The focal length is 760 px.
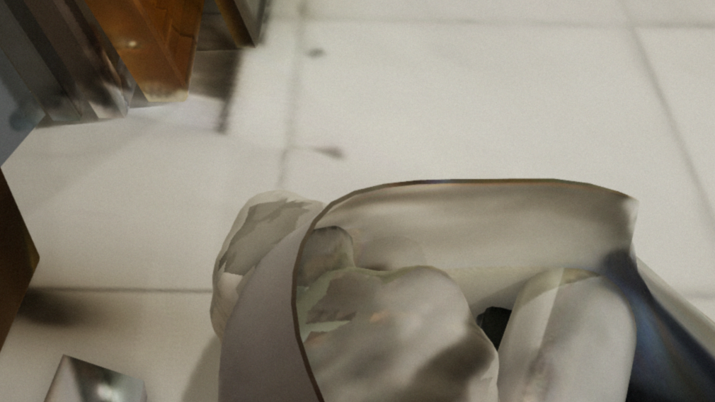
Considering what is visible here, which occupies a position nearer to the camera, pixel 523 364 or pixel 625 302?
pixel 523 364

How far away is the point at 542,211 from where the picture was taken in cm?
38.1

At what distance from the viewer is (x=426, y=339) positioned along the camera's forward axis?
0.327 metres

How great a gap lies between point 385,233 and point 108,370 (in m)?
0.178

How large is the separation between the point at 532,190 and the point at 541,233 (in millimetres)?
43

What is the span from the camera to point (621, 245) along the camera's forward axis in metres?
0.394

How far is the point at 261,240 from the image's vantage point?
36.5cm

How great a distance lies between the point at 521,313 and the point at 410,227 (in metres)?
0.074

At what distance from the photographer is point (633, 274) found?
39.9 centimetres

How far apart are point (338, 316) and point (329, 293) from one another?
1.3 cm

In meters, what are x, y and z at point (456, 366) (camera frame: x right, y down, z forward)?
(0.043, 0.072, 0.331)

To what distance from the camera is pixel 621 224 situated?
384mm

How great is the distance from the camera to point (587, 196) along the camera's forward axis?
1.212ft

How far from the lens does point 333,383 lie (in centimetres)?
31.8

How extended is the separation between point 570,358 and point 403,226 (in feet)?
0.348

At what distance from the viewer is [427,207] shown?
37.3 cm

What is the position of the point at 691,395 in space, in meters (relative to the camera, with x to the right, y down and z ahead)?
(0.170, 0.099, 0.389)

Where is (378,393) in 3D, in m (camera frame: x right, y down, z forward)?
(0.009, 0.079, 0.314)

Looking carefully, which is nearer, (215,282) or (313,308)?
(313,308)

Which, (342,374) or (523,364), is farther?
(523,364)

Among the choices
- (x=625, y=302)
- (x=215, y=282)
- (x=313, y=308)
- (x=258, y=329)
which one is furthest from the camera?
(x=625, y=302)

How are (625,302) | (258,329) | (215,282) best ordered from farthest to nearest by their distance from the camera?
(625,302) > (215,282) > (258,329)

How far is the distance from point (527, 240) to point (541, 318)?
0.042 metres
